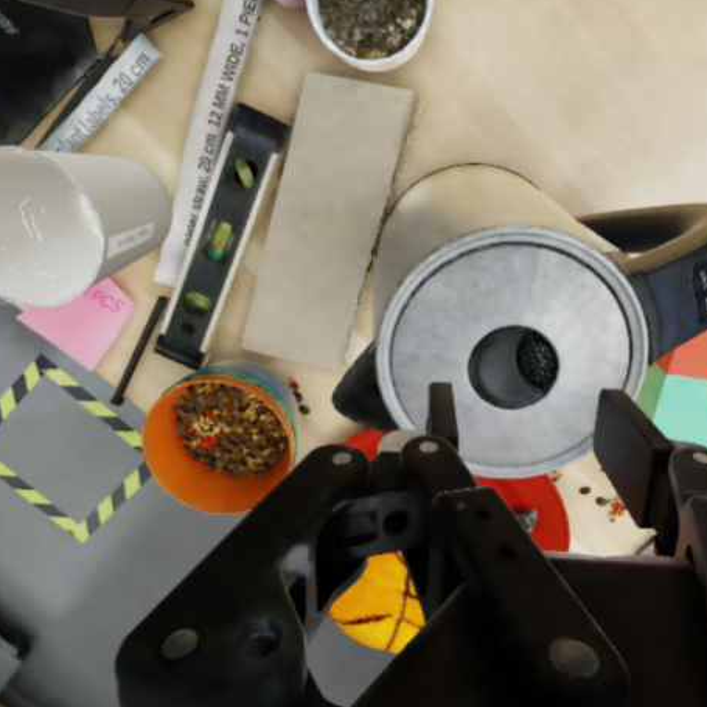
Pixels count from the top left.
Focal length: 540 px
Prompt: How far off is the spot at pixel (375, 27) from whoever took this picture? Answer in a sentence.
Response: The camera sees the spot at pixel (375, 27) at a depth of 344 mm.

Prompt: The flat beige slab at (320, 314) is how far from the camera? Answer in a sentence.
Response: The distance from the camera to the flat beige slab at (320, 314) is 448 mm.

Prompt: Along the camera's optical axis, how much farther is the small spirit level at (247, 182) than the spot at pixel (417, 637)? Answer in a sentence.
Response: The depth of the small spirit level at (247, 182) minus the depth of the spot at pixel (417, 637) comes out to 335 mm.

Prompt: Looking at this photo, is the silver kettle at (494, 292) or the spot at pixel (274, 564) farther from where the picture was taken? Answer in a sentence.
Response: Of the silver kettle at (494, 292) and the spot at pixel (274, 564), the more remote from the camera is the silver kettle at (494, 292).

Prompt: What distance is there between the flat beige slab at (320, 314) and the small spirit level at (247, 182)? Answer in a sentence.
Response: The straight-line distance between the flat beige slab at (320, 314) and the small spirit level at (247, 182) is 118 mm.

